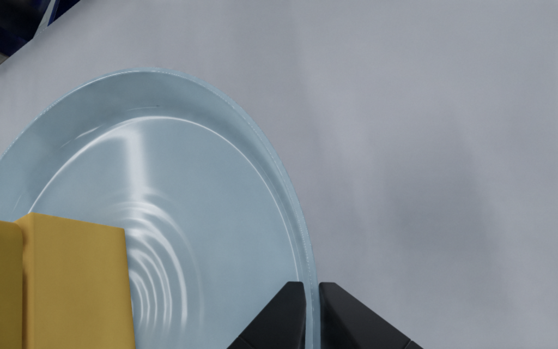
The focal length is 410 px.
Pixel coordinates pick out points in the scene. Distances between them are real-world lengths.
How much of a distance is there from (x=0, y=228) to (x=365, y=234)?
0.522 ft

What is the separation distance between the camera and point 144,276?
152 millimetres

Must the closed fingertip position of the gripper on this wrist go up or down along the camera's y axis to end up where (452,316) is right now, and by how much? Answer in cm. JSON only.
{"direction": "down", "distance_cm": 3.1}

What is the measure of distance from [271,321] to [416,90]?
180 millimetres

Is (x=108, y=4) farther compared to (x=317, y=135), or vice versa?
(x=108, y=4)

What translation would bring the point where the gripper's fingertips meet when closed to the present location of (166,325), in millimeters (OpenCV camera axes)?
(-46, 19, 36)

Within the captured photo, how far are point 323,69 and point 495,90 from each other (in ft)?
0.32

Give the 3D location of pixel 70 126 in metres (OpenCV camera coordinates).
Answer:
(-0.094, -0.021, 0.185)

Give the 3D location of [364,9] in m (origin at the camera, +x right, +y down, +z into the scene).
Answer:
(0.053, -0.102, 0.254)

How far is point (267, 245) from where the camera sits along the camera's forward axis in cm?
13.1

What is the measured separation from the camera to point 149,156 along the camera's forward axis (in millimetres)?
167

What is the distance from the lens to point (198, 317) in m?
0.14

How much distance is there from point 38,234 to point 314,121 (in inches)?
6.42

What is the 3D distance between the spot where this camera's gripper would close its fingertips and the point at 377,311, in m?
0.11

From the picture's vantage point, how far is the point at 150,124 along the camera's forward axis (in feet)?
0.56

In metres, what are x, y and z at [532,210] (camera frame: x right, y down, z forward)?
(0.112, 0.016, 0.181)

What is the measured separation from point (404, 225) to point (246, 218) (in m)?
0.10

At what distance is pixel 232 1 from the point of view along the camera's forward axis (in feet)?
1.04

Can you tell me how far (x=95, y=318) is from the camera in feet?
0.45

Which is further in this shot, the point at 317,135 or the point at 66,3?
the point at 66,3

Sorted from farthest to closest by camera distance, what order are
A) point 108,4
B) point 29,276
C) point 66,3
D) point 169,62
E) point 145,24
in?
1. point 66,3
2. point 108,4
3. point 145,24
4. point 169,62
5. point 29,276

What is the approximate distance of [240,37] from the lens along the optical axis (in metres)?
0.30

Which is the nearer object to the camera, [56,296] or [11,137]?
[56,296]

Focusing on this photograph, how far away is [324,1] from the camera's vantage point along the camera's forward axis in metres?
0.27

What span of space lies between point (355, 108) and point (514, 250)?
10.9 centimetres

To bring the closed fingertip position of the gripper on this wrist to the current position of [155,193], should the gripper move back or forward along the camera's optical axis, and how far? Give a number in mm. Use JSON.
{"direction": "forward", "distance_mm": 54}

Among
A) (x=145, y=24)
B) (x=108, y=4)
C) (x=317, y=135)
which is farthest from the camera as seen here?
(x=108, y=4)
